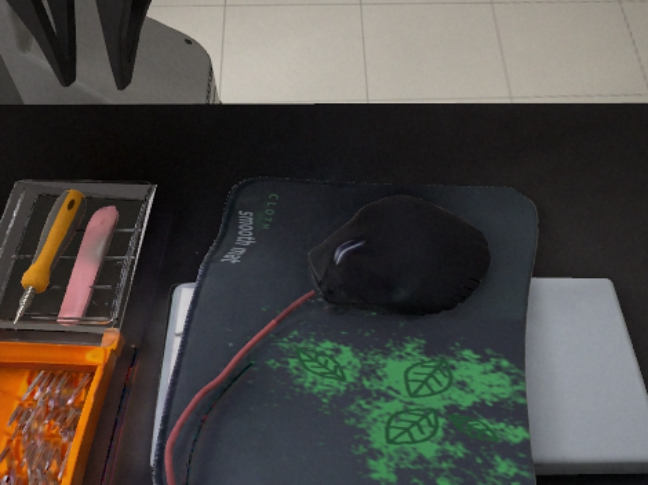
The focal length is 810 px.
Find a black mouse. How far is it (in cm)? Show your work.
Pixel: (412, 277)
Endpoints: (320, 244), (489, 266)
Size in pixels = sqrt((489 - 320)**2 + (266 - 244)**2) = 170 px
Real size ~ 10.8 cm
Depth = focal length * real size / size in pixels = 810 * 10.8 / 170 = 51.5 cm
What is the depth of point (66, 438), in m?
0.455
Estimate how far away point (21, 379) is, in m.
0.475
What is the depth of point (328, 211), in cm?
55.0
